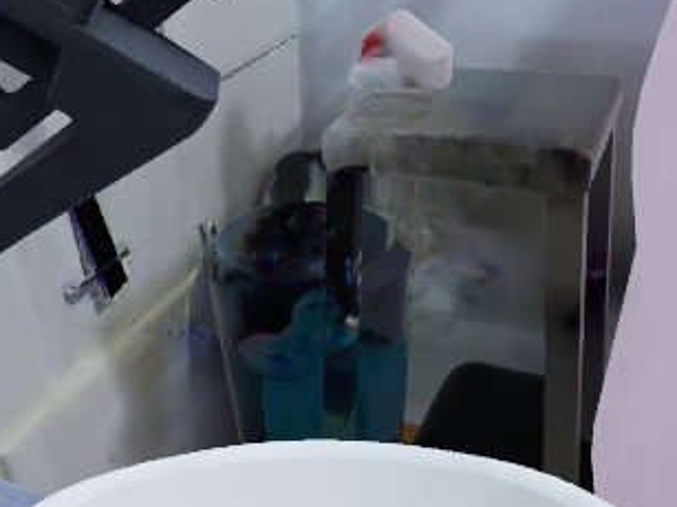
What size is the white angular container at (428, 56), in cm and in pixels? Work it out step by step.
Physical size ≈ 8.4 cm
Edge pixels: (360, 49), (452, 49)
Size in the image = 452 - 360 = 92 px
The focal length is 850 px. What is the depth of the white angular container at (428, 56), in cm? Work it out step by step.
Distance from the camera = focal length · physical size / size in the image = 850 · 8.4 / 92 = 77.6 cm
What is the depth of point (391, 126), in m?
0.787
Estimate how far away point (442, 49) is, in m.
0.774
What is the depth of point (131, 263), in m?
0.960
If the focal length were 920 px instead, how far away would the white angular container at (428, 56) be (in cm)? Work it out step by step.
Distance from the camera = focal length · physical size / size in the image = 920 · 8.4 / 92 = 84.0 cm
